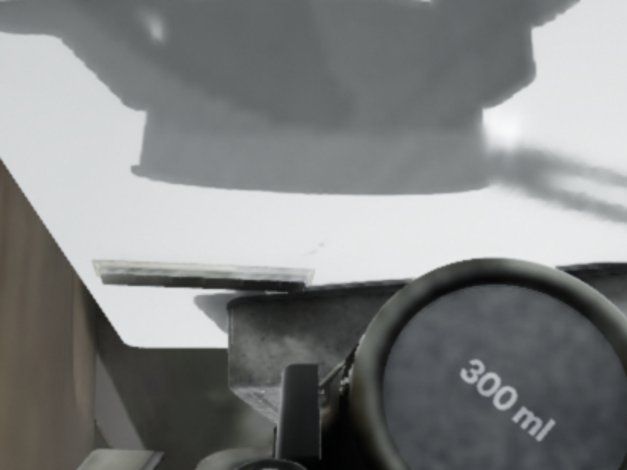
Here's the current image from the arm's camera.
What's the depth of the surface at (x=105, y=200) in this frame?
22.7 cm
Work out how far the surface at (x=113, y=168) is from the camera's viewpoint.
21.2 cm
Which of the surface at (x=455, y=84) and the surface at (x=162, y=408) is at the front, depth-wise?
the surface at (x=455, y=84)
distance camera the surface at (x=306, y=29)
16.5 cm
